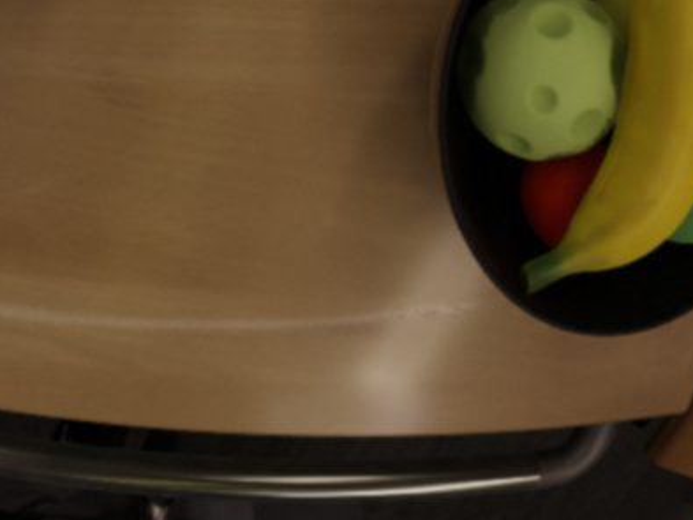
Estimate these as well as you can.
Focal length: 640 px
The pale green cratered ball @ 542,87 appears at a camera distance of 194 mm.
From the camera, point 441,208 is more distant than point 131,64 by 44 mm.
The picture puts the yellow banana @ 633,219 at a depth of 198 mm.
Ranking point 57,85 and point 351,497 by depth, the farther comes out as point 351,497.
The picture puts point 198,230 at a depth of 253 mm.
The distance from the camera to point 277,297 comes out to 269 mm.
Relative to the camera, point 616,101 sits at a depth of 200 mm.
